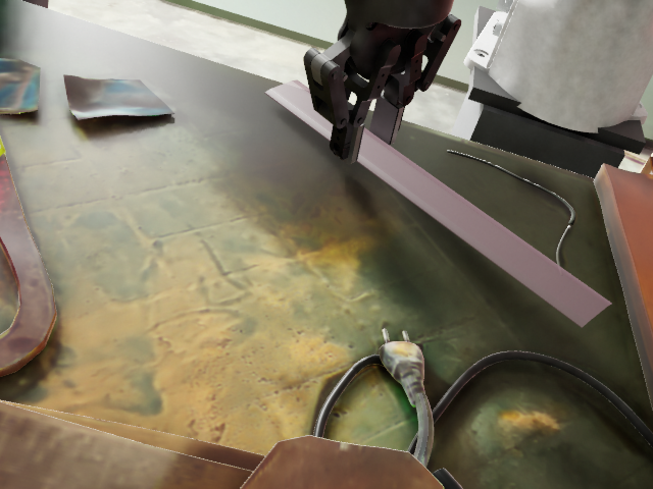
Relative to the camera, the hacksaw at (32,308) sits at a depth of 45.7 centimetres.
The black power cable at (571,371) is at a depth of 52.3 centimetres.
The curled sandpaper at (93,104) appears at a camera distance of 62.0 centimetres.
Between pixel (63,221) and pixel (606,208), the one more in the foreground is pixel (63,221).
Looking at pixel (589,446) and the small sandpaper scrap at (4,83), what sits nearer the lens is pixel (589,446).
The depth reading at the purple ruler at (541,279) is 56.5 centimetres.
